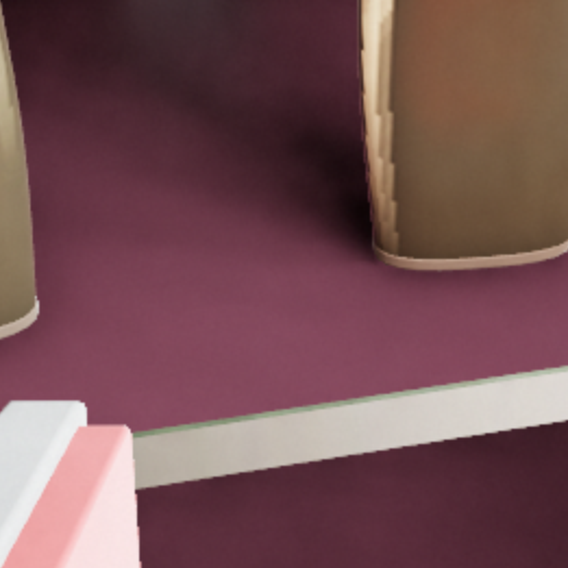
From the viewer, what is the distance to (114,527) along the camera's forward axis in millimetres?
80

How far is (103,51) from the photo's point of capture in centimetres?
24.2

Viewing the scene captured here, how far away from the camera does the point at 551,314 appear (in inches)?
7.41

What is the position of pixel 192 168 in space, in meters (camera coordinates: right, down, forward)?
(-0.014, -0.018, 0.216)

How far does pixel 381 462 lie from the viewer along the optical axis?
14.88 inches

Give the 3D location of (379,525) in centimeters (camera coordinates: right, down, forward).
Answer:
(2.6, 6.4, 36.3)

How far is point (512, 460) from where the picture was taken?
375 mm

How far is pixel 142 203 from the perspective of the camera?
0.692 ft

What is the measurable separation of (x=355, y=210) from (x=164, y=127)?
0.038 m

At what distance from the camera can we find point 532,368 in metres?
0.181

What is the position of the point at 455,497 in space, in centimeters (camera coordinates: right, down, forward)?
(4.6, 5.7, 36.7)

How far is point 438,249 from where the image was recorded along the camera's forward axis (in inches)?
7.56

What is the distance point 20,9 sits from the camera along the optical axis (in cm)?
25.3
